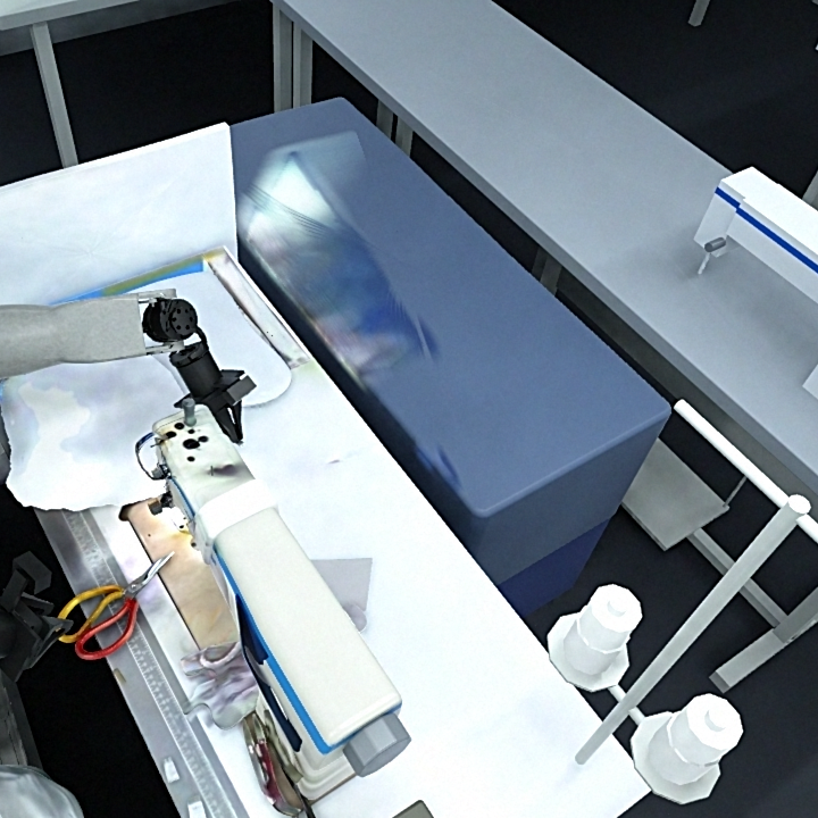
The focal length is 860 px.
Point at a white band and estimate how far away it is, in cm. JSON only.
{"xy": [208, 514], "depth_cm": 105.9}
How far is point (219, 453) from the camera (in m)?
1.12
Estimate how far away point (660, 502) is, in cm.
219.6
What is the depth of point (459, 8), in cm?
238.2
